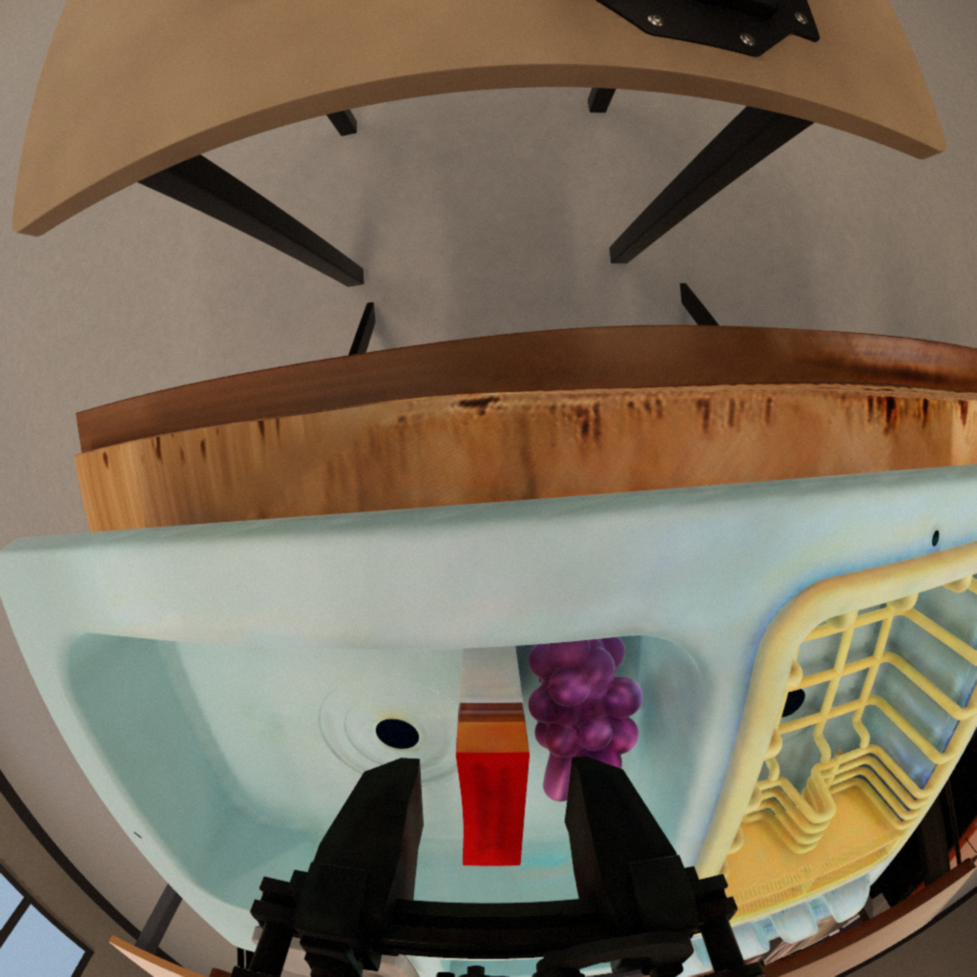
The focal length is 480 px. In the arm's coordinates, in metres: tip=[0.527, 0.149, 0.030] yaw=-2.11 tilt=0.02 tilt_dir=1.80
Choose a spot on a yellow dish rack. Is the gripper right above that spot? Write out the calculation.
Yellow dish rack: pixel (835, 834)
Where the gripper would land: (497, 668)
Gap right in the picture ≈ 0.158 m
Gap up in the picture ≈ -0.086 m
Picture right, in the arm's axes = (cos(yaw), sin(yaw)) = (cos(-2.11), sin(-2.11)) = (-0.513, -0.858)
Picture up, in the arm's axes = (-sin(yaw), cos(yaw)) = (0.858, -0.513)
Move = gap right × picture right + gap up × picture up = 0.158 × (-0.513, -0.858) + (-0.086) × (0.858, -0.513) = (-0.155, -0.091) m
Goal = tip + move = (0.527, 0.149) + (-0.155, -0.091) = (0.372, 0.058) m
Distance to move = √((-0.155)² + (-0.091)²) = 0.180 m
Lined up (within 0.02 m)? 0.180 ≥ 0.02, so no
